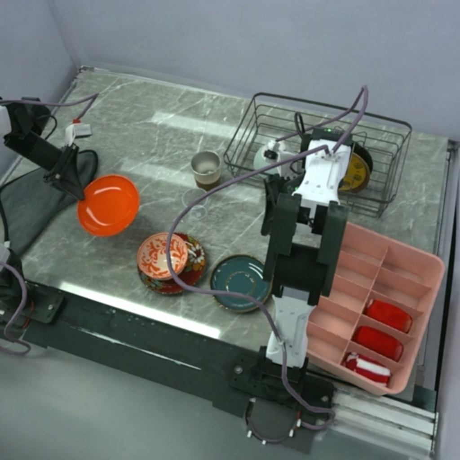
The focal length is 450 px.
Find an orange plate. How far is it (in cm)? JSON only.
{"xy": [103, 209], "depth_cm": 105.1}
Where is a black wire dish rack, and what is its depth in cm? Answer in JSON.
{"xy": [376, 115], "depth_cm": 111.4}
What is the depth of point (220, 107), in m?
1.325
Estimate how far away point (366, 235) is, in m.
0.991
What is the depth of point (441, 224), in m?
1.120
